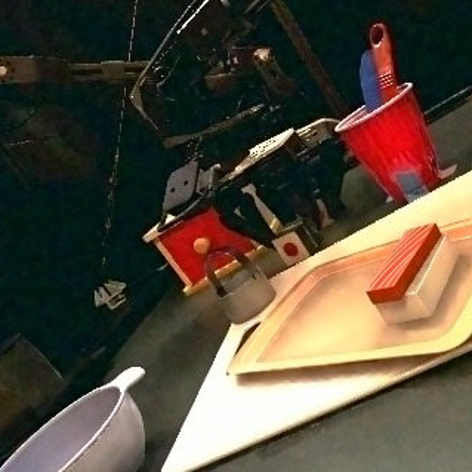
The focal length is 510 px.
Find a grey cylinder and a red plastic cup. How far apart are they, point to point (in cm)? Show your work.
Grey cylinder: pixel (243, 298), depth ≈ 50.4 cm
Red plastic cup: pixel (394, 159), depth ≈ 55.2 cm
Offset in the image plane ≈ 21.2 cm
Depth offset = 55.2 - 50.4 = 4.8 cm
Total distance = √(offset in the image plane² + depth offset²) = √(21.2² + 4.8²) = 21.7 cm
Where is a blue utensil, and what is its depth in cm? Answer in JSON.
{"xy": [370, 86], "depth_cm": 60.5}
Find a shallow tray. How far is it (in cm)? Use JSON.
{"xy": [320, 302], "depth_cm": 43.9}
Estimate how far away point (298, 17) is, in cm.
84.3
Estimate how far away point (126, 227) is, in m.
1.002
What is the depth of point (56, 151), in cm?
96.4
